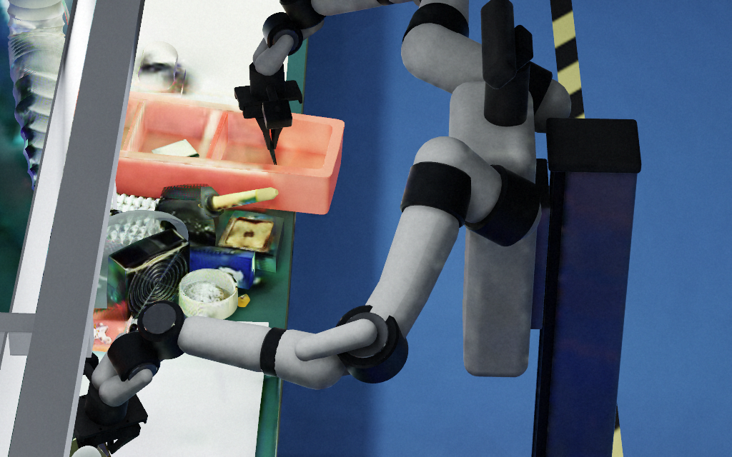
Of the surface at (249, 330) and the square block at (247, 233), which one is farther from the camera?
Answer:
square block at (247, 233)
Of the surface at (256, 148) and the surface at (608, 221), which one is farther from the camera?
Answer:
surface at (256, 148)
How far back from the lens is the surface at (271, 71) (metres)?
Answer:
4.33
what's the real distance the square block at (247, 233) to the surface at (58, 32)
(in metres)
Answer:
0.44
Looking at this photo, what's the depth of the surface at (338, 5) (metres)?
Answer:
4.26
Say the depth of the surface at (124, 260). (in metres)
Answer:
4.11
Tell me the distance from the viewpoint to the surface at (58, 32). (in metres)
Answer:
4.33
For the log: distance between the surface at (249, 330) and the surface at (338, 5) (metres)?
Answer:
0.85
